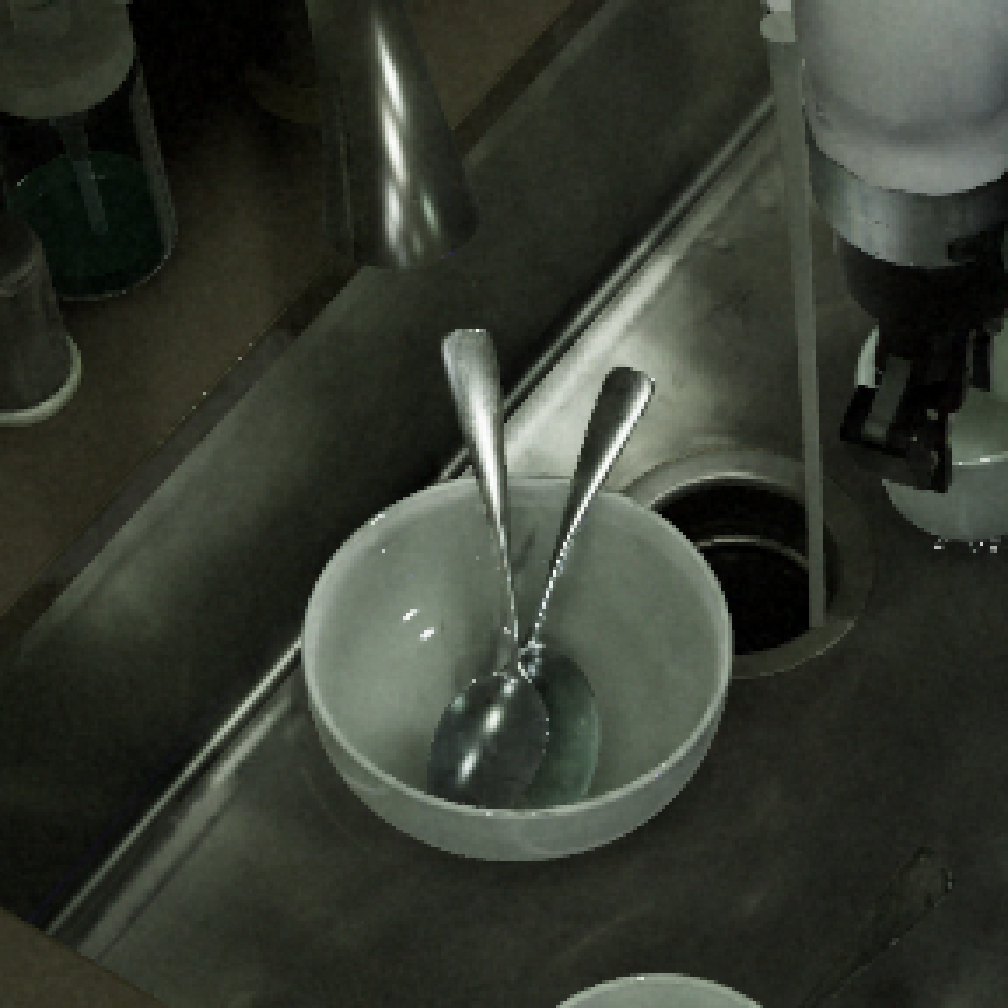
Would you say the white bowl @ (600, 701) is wider than 0.95 ft?
=> No.
How much distance separates the camera from the spoon @ (624, 383) in feet? A rough figure will do. Reply in plain English.
=> The distance between the lens and the spoon @ (624, 383) is 5 ft.
Estimate how far from the lens the faucet @ (379, 169) is. Report lengths in feet. A rough figure will do. Reply in plain English.
=> Relative to the camera, the faucet @ (379, 169) sits at a depth of 4 ft.
